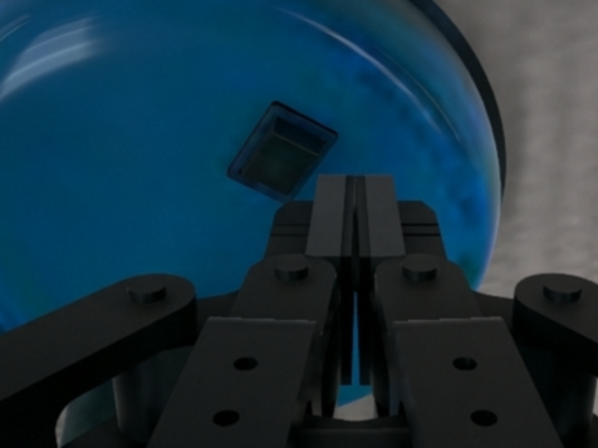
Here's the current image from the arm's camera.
**Question:** How far to go forward till I'm level with the spot at pixel (163, 211) (centimetres)? Digits only.
**Answer:** 3

**Question:** In the gripper's frame, what is the left/right and up/down move toward the spot at pixel (122, 43) (centimetres)?
**Answer:** 4 to the left / 3 up

**Question:** Relative to my fingertips, how far to the side is the spot at pixel (163, 211) (centimetres)?
**Answer:** 4 to the left

**Question:** From the tips of the fingers, how far forward along the approach axis is the spot at pixel (122, 43) (centimetres)? Digits only.
**Answer:** 2

